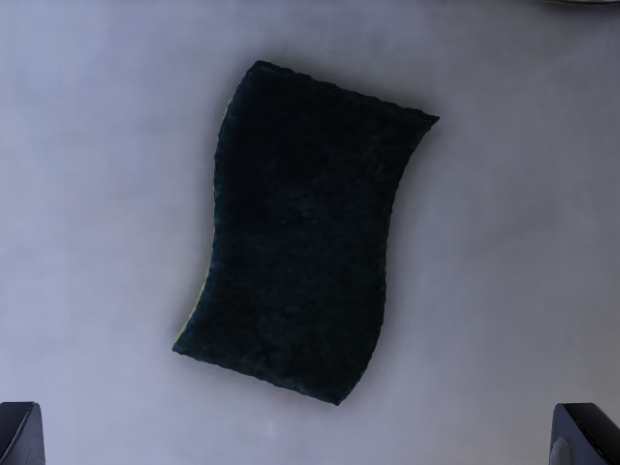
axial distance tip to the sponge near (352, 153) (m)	0.15
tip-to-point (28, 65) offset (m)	0.09 left, 0.06 up, 0.18 forward
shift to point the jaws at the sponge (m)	0.03 right, 0.03 up
